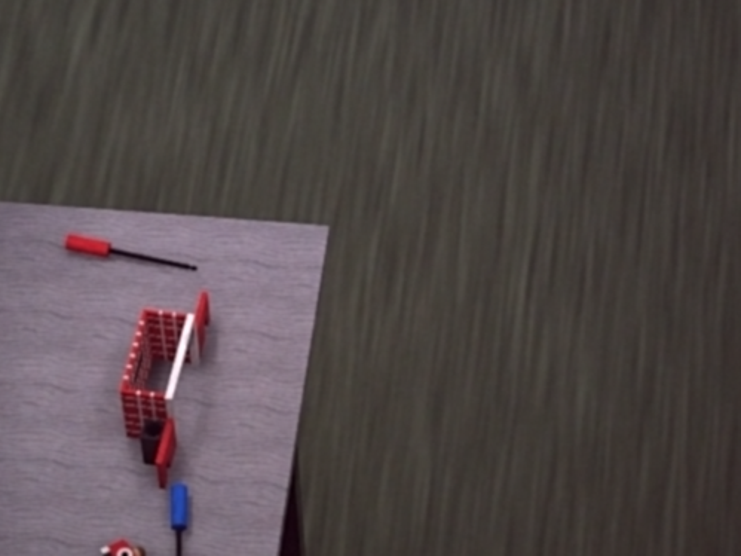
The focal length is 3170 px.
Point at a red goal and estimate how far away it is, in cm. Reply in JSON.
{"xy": [150, 411], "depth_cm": 273.2}
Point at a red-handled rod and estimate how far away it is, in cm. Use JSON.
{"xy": [101, 251], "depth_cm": 289.1}
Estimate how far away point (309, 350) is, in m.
2.823
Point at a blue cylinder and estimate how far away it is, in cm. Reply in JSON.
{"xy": [180, 527], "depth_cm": 269.7}
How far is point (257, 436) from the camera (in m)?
2.764
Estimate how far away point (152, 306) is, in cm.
286.1
